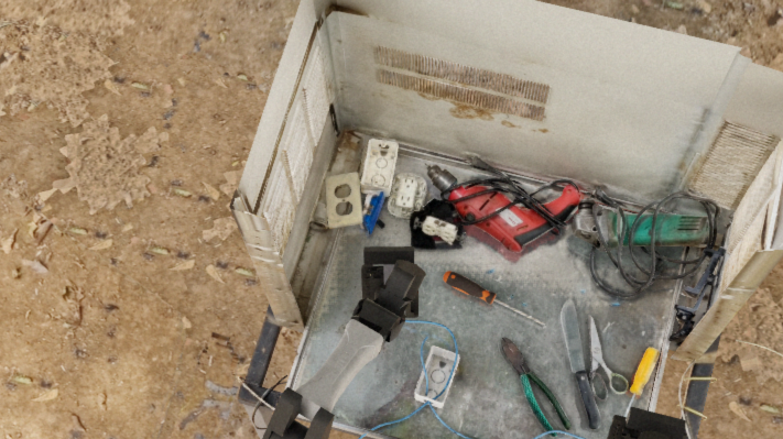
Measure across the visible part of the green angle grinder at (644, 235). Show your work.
Physical size ≈ 17.6 cm
Edges: (640, 293), (647, 205)
Apparent size = √((647 - 640)² + (293 - 205)²) = 88 px
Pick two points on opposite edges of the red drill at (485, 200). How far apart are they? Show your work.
Physical size ≈ 26.8 cm
Edges: (437, 188), (565, 222)
Apparent size = √((565 - 437)² + (222 - 188)²) = 132 px
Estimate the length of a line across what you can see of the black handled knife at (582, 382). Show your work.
Physical size ≈ 26.4 cm
Edges: (564, 302), (594, 429)
Apparent size = √((594 - 564)² + (429 - 302)²) = 130 px
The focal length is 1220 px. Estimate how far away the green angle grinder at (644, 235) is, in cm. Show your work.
Distance from the camera = focal length · physical size / apparent size = 1220 · 17.6 / 88 = 244.0 cm
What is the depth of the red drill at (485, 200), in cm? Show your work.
Distance from the camera = focal length · physical size / apparent size = 1220 · 26.8 / 132 = 247.7 cm
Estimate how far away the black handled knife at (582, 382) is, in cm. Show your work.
Distance from the camera = focal length · physical size / apparent size = 1220 · 26.4 / 130 = 247.8 cm
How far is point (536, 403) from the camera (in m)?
2.361
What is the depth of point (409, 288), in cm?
211.5
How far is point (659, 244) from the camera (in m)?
2.413
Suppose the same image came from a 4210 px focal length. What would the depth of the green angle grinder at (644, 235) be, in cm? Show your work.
Distance from the camera = focal length · physical size / apparent size = 4210 · 17.6 / 88 = 842.0 cm
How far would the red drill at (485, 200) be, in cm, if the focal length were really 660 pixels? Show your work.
Distance from the camera = focal length · physical size / apparent size = 660 · 26.8 / 132 = 134.0 cm
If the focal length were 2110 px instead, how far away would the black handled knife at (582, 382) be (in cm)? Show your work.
Distance from the camera = focal length · physical size / apparent size = 2110 · 26.4 / 130 = 428.5 cm
